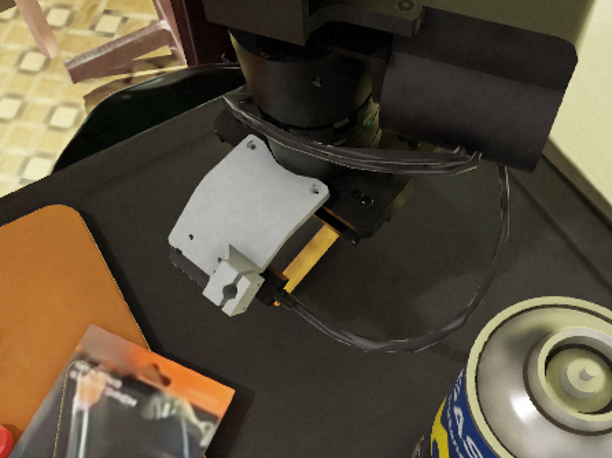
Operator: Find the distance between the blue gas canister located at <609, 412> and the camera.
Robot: 211 millimetres
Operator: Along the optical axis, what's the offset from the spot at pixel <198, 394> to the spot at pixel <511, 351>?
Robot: -169 millimetres
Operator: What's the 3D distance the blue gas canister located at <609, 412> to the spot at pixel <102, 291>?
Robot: 320 millimetres
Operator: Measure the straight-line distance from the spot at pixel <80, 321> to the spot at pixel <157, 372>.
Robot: 64 millimetres
